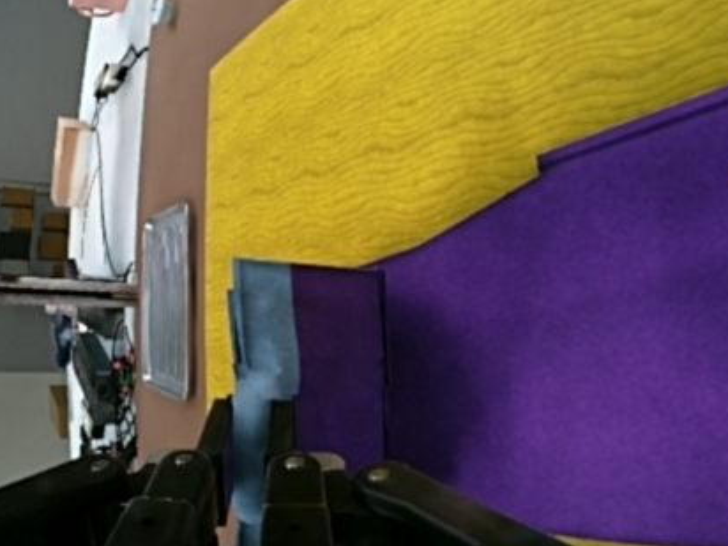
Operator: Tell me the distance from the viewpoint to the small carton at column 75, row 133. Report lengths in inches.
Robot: 47.6 inches.
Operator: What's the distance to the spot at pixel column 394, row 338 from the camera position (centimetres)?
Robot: 25.7 centimetres.
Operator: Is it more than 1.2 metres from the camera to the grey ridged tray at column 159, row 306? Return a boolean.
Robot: False
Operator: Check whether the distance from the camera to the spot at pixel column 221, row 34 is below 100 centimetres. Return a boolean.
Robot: True
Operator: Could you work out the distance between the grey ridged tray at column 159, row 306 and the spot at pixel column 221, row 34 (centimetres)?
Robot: 39.0 centimetres.
